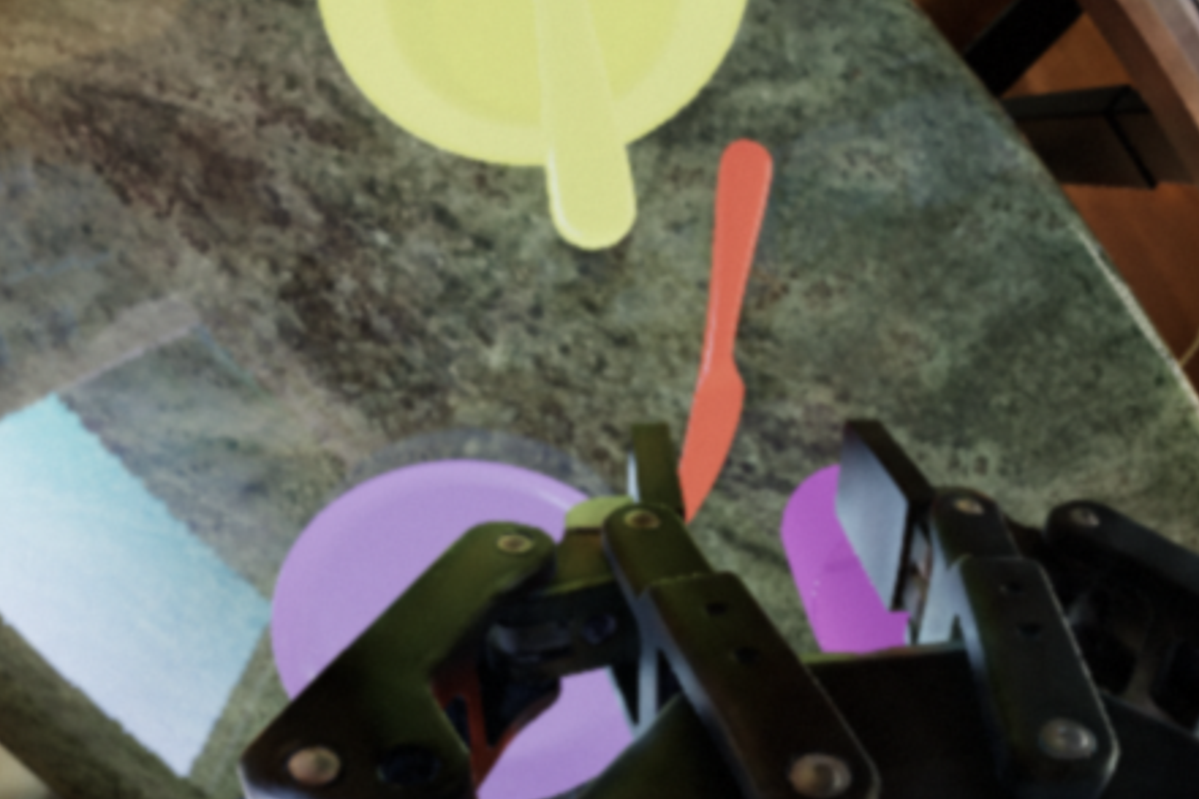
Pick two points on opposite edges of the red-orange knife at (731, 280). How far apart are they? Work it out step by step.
Physical size: about 16.0 cm
Endpoints: (702, 499), (750, 141)
Size in the image = sqrt((750 - 702)^2 + (499 - 141)^2) = 361 px
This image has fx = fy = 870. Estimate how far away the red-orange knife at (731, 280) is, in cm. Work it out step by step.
Distance = focal length * physical size / size in the image = 870 * 16.0 / 361 = 38.6 cm
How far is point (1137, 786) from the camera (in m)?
0.071
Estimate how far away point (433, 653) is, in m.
0.093
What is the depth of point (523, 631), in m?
0.118
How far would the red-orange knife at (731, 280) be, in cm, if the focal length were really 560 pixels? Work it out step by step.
Distance = focal length * physical size / size in the image = 560 * 16.0 / 361 = 24.8 cm
